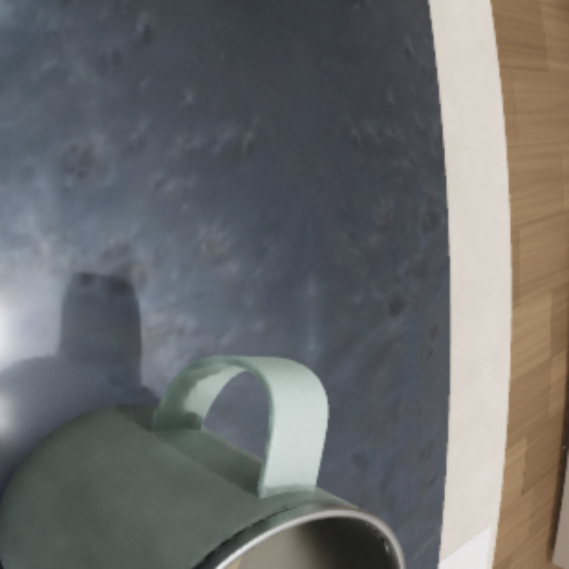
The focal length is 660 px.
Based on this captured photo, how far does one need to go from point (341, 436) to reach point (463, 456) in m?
0.11

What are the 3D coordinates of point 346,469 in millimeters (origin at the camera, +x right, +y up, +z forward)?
(30, -84, 294)

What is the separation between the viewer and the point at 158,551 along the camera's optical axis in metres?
0.14

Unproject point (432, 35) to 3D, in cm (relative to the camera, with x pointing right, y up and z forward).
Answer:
(7.6, 11.8, 30.3)

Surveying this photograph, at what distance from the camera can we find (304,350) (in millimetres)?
267

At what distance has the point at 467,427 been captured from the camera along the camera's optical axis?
0.36 m

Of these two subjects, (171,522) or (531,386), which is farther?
(531,386)

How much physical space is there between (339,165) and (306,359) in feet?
0.26

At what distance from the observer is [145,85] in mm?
208

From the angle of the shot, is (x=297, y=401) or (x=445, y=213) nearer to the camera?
(x=297, y=401)

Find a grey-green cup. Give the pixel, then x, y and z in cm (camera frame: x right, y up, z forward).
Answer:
(99,555), at (-4.2, -6.6, 14.7)

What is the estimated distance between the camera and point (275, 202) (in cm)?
24.9

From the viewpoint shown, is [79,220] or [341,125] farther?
[341,125]

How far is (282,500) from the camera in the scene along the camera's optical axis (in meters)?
0.15

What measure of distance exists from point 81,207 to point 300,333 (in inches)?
4.15

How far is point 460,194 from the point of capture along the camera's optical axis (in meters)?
0.33

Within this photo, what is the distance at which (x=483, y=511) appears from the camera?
1.260 ft

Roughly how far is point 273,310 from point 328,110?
3.27 inches
